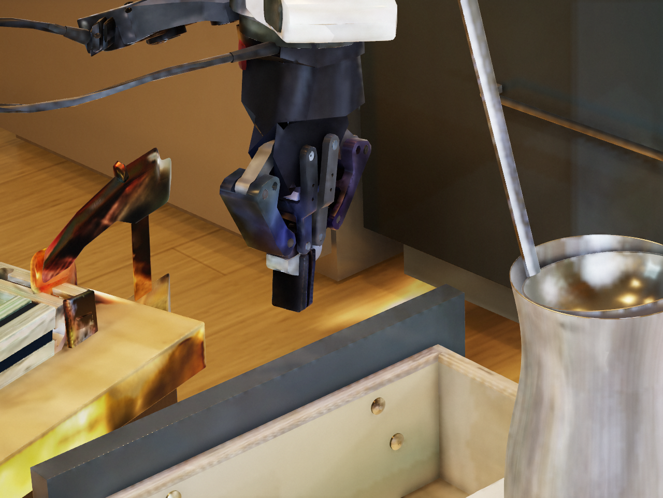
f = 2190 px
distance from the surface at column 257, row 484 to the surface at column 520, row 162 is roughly 1.73 m
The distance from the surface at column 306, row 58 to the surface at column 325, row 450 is 0.24 m.
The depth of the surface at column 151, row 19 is 1.22 m.
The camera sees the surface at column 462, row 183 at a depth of 3.06 m.
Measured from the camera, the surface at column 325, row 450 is 1.30 m away.
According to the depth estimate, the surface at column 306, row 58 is 1.22 m from the camera.
